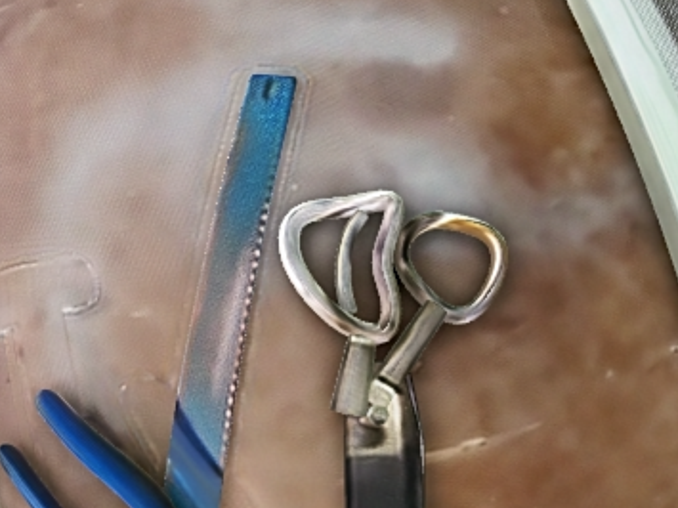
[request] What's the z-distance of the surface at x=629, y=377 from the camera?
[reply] 9.0 in
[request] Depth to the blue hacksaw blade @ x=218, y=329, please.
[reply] 9.9 in
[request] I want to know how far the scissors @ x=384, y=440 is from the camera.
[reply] 9.0 in
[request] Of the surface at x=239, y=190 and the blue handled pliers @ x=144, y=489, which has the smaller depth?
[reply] The blue handled pliers @ x=144, y=489
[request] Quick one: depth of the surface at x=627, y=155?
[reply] 9.9 in
